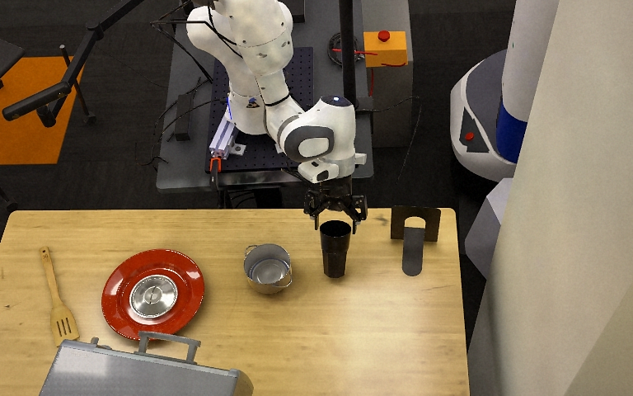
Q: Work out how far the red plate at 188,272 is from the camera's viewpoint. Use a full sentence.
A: The distance from the camera to the red plate at 188,272 comes out to 6.2 ft.
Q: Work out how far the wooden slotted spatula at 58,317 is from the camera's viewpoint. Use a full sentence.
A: The distance from the camera to the wooden slotted spatula at 58,317 comes out to 6.1 ft.
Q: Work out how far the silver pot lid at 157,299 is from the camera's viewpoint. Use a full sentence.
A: The distance from the camera to the silver pot lid at 157,299 comes out to 6.1 ft.
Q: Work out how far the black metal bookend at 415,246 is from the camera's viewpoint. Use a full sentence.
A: The distance from the camera to the black metal bookend at 415,246 comes out to 6.3 ft.
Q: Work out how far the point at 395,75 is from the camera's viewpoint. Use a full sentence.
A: The distance from the camera to the point at 395,75 comes out to 8.7 ft.
